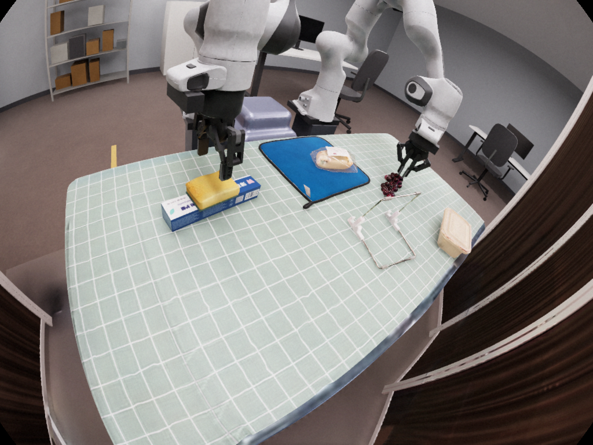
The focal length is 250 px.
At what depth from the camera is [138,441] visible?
19.8 centimetres

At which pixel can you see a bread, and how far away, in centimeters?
(343, 160), 73.7 centimeters

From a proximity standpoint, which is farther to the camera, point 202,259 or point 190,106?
point 202,259

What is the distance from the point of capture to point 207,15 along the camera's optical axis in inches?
9.14

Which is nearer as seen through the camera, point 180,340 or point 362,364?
point 180,340

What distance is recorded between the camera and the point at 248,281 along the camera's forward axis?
0.441 meters

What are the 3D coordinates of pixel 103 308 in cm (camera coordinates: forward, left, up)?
(31.3, 32.9, -14.7)

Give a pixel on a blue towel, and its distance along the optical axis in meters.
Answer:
[295, 154], 0.770 meters

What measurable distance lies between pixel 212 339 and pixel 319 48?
961mm

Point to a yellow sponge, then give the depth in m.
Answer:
(207, 187), 0.462 m

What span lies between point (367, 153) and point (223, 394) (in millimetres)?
937

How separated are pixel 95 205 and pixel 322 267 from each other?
1.775ft

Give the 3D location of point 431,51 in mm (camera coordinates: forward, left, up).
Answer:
(570, -431, 544)

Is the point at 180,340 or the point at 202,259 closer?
the point at 180,340

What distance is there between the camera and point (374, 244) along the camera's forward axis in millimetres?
600

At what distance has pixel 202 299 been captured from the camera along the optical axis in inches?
15.40

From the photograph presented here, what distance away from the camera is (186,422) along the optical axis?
9.71 inches

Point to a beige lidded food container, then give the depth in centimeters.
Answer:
(445,241), 64.5 centimeters

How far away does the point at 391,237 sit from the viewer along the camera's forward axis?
2.082 ft

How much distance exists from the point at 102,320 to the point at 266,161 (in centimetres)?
58.4

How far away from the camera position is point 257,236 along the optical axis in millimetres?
517
